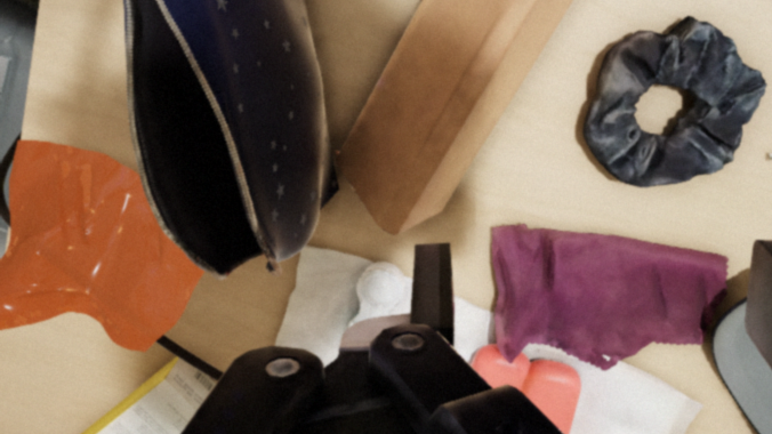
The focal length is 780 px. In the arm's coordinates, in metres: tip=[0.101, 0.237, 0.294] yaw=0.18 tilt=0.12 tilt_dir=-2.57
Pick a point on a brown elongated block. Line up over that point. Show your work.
Brown elongated block: at (481, 30)
Going straight down, the gripper lands at: (558, 28)
Gap right in the picture ≈ -0.040 m
Gap up in the picture ≈ 0.009 m
Picture right, in the arm's axes = (cos(yaw), sin(yaw)) = (cos(0.18), sin(0.18)) = (0.984, 0.179)
Picture up, in the arm's axes = (-sin(yaw), cos(yaw)) = (-0.179, 0.984)
Move = gap right × picture right + gap up × picture up = -0.040 × (0.984, 0.179) + 0.009 × (-0.179, 0.984) = (-0.041, 0.002) m
Goal = tip + move = (0.101, 0.237) + (-0.041, 0.002) = (0.060, 0.239) m
Distance to move = √((-0.041)² + 0.002²) = 0.041 m
Lined up before moving (within 0.02 m)? 0.041 ≥ 0.02, so no
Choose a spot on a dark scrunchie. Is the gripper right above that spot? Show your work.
Dark scrunchie: at (626, 145)
Going straight down, the gripper lands at: (558, 28)
Gap right in the picture ≈ 0.040 m
Gap up in the picture ≈ -0.061 m
Picture right, in the arm's axes = (cos(yaw), sin(yaw)) = (cos(0.18), sin(0.18)) = (0.984, 0.179)
Picture up, in the arm's axes = (-sin(yaw), cos(yaw)) = (-0.179, 0.984)
Move = gap right × picture right + gap up × picture up = 0.040 × (0.984, 0.179) + (-0.061) × (-0.179, 0.984) = (0.050, -0.053) m
Goal = tip + move = (0.101, 0.237) + (0.050, -0.053) = (0.151, 0.184) m
Distance to move = √(0.050² + (-0.053)²) = 0.073 m
Lined up (within 0.02 m)? 0.073 ≥ 0.02, so no
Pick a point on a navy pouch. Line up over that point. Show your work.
Navy pouch: at (195, 86)
Going straight down, the gripper lands at: (558, 28)
Gap right in the picture ≈ -0.201 m
Gap up in the picture ≈ -0.028 m
Picture right, in the arm's axes = (cos(yaw), sin(yaw)) = (cos(0.18), sin(0.18)) = (0.984, 0.179)
Picture up, in the arm's axes = (-sin(yaw), cos(yaw)) = (-0.179, 0.984)
Move = gap right × picture right + gap up × picture up = -0.201 × (0.984, 0.179) + (-0.028) × (-0.179, 0.984) = (-0.193, -0.064) m
Goal = tip + move = (0.101, 0.237) + (-0.193, -0.064) = (-0.092, 0.173) m
Distance to move = √((-0.193)² + (-0.064)²) = 0.203 m
Lined up before moving (within 0.02 m)? 0.203 ≥ 0.02, so no
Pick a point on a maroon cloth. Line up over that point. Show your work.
Maroon cloth: at (552, 297)
Going straight down, the gripper lands at: (558, 28)
Gap right in the picture ≈ 0.003 m
Gap up in the picture ≈ -0.164 m
Picture right, in the arm's axes = (cos(yaw), sin(yaw)) = (cos(0.18), sin(0.18)) = (0.984, 0.179)
Picture up, in the arm's axes = (-sin(yaw), cos(yaw)) = (-0.179, 0.984)
Move = gap right × picture right + gap up × picture up = 0.003 × (0.984, 0.179) + (-0.164) × (-0.179, 0.984) = (0.032, -0.161) m
Goal = tip + move = (0.101, 0.237) + (0.032, -0.161) = (0.133, 0.076) m
Distance to move = √(0.032² + (-0.161)²) = 0.164 m
Lined up before moving (within 0.02 m)? 0.164 ≥ 0.02, so no
